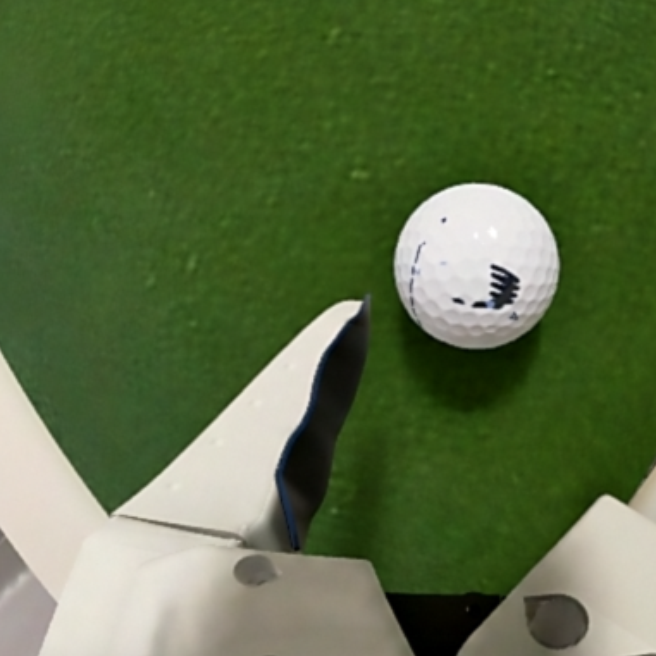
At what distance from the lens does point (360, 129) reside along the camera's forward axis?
0.160 meters

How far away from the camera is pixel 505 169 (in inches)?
6.00

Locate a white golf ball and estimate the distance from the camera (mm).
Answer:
(460, 259), 119 mm

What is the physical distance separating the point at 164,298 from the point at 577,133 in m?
0.144

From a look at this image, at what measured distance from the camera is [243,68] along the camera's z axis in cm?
16.5

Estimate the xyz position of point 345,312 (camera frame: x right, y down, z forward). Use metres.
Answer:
(0.003, -0.003, 0.106)

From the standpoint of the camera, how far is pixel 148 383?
0.190m

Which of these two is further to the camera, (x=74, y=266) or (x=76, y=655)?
(x=74, y=266)

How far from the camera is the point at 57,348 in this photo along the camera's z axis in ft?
0.650

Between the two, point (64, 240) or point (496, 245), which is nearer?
point (496, 245)

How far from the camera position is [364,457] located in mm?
177

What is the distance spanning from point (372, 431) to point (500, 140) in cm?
9.9

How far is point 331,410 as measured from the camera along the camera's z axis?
91mm

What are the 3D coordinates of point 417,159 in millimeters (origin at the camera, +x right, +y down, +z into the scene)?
(26, -51, 158)

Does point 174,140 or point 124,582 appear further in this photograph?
point 174,140

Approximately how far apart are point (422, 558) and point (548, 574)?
14.9 centimetres

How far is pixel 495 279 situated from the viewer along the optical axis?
0.118 m

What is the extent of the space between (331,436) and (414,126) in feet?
0.345
